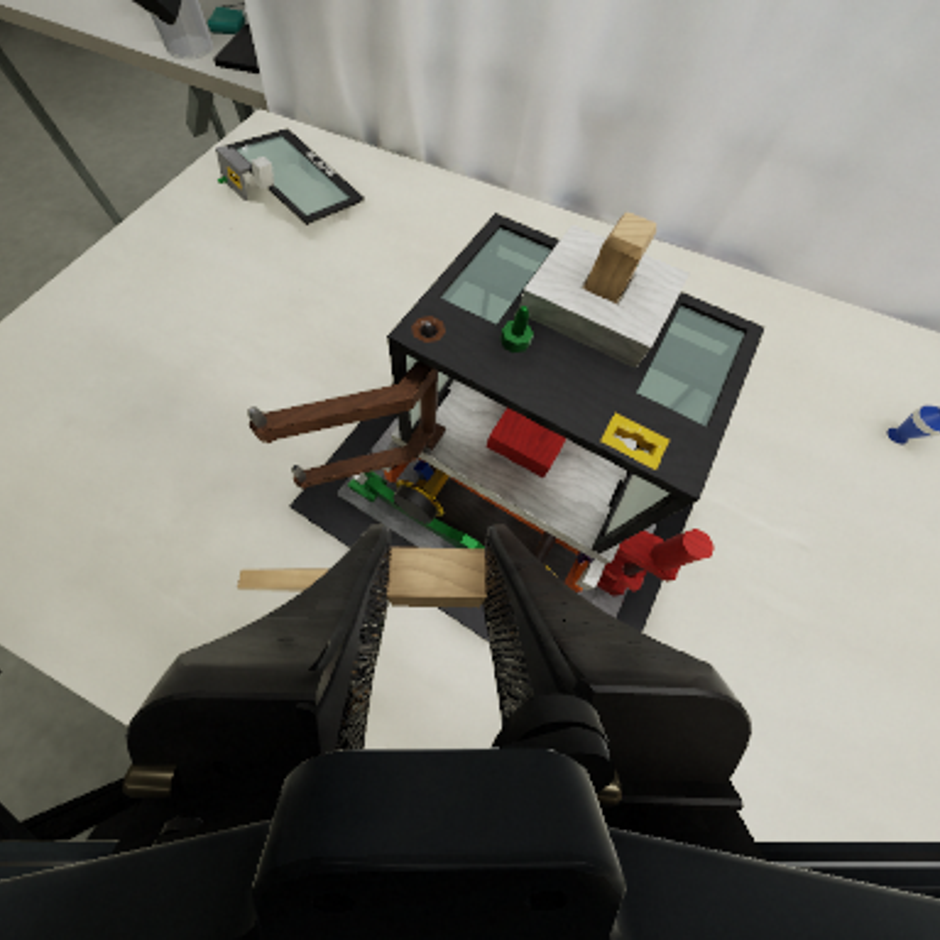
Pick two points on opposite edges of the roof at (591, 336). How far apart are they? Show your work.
Physical size ~ 14.8 cm
Endpoints: (450, 262), (732, 411)
Apparent size = sqrt((732 - 450)**2 + (411 - 262)**2) = 319 px
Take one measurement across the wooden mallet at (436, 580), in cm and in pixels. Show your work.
Physical size ~ 1.7 cm
Endpoints: (436, 548), (436, 606)
Apparent size = 606 - 548 = 58 px
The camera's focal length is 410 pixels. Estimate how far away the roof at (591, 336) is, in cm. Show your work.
Distance from the camera = focal length * physical size / apparent size = 410 * 14.8 / 319 = 19.0 cm
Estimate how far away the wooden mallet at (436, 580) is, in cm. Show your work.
Distance from the camera = focal length * physical size / apparent size = 410 * 1.7 / 58 = 12.0 cm
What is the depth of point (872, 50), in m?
0.334
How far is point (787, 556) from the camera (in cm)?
35.7
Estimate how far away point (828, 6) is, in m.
0.326
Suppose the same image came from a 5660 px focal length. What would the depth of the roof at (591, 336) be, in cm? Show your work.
Distance from the camera = focal length * physical size / apparent size = 5660 * 14.8 / 319 = 262.6 cm
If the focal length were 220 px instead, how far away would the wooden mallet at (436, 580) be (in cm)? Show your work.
Distance from the camera = focal length * physical size / apparent size = 220 * 1.7 / 58 = 6.4 cm
